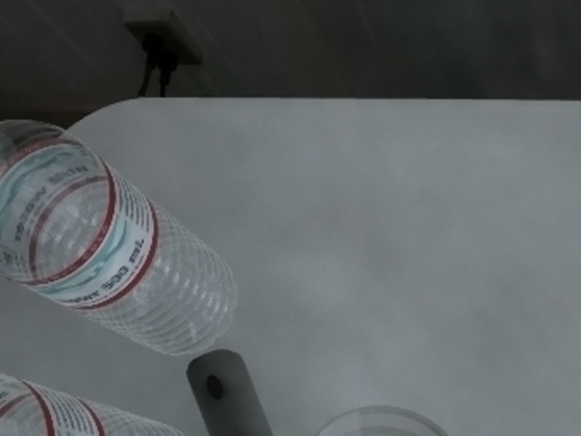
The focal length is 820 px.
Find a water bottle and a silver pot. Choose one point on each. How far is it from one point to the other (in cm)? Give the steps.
Water bottle: pixel (36, 209), depth ≈ 29.7 cm
Silver pot: pixel (221, 375), depth ≈ 32.1 cm
Gap across the image ≈ 8.9 cm
Depth gap = 32.1 − 29.7 = 2.4 cm
Straight-line distance = √(gap across the image² + depth gap²) = √(8.9² + 2.4²) = 9.2 cm
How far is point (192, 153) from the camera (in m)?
0.490
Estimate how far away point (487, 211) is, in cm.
43.0
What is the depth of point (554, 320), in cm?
40.4
